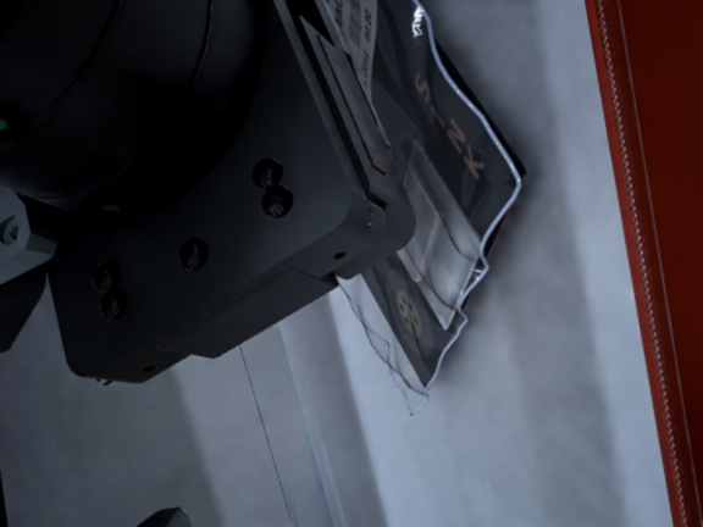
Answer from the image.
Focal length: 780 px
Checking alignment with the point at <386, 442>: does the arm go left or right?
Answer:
left
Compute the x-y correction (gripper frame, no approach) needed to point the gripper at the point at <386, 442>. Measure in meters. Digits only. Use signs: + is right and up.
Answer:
[-0.037, -0.189]
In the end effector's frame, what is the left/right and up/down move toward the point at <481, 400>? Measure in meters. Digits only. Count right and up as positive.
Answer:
[0.008, -0.086]
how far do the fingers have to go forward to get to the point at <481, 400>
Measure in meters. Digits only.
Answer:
0.146
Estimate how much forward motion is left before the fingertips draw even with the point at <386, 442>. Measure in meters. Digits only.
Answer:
0.251
